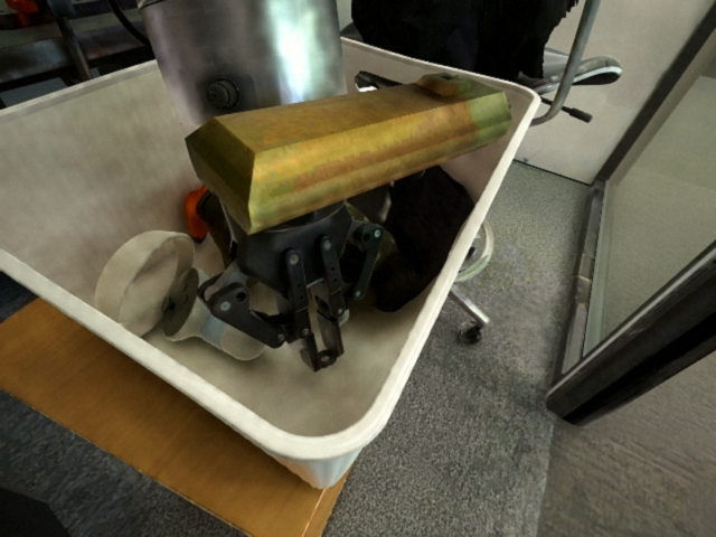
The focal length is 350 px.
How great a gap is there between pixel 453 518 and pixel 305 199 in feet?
3.052

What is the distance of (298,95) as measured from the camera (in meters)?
0.151

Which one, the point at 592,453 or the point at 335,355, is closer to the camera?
the point at 335,355

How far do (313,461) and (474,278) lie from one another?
4.246 feet

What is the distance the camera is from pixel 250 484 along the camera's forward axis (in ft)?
0.823

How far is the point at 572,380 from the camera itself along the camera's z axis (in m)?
0.904

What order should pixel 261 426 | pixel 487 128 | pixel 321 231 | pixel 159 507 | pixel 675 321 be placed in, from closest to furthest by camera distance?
1. pixel 261 426
2. pixel 487 128
3. pixel 321 231
4. pixel 675 321
5. pixel 159 507

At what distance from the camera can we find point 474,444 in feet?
2.968

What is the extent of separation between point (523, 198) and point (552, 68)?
119.7 centimetres

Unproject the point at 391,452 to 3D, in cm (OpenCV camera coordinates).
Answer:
(8.2, 46.0, 87.3)

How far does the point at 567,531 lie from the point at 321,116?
1.056 metres

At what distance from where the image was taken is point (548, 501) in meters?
0.831

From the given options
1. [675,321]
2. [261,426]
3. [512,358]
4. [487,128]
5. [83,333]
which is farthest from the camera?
[512,358]

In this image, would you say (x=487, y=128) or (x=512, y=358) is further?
(x=512, y=358)

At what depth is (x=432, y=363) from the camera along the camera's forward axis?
105.6cm

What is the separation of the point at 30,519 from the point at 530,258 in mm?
1592

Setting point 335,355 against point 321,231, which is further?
point 335,355

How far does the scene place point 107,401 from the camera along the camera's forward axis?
0.282 metres

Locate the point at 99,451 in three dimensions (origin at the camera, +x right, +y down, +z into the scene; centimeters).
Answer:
(-60.5, 42.8, 81.7)

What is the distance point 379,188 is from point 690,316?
25.65 inches

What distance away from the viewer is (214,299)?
0.194 meters

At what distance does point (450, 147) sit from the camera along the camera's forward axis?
0.464 ft

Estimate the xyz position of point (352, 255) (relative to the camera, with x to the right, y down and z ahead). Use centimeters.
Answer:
(-0.4, -1.0, 27.2)
